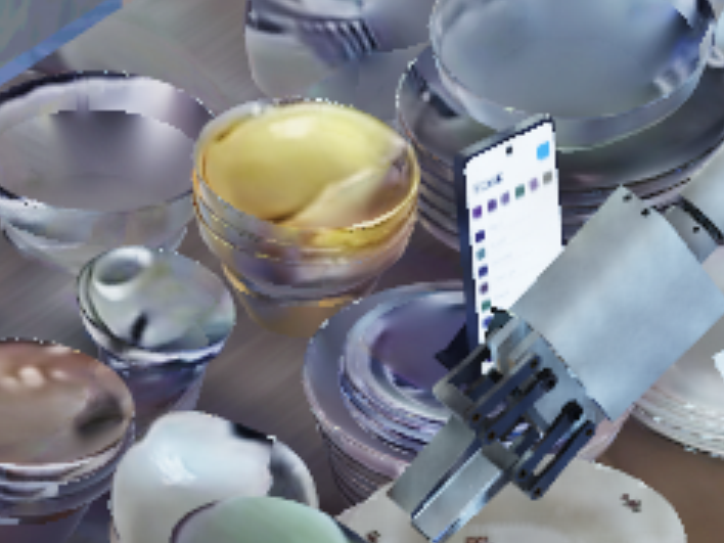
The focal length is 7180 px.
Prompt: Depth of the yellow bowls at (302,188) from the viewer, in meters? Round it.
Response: 4.4

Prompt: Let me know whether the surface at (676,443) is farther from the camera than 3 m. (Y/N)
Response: Y

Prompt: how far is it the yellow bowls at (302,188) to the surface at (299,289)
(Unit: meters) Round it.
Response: 0.1

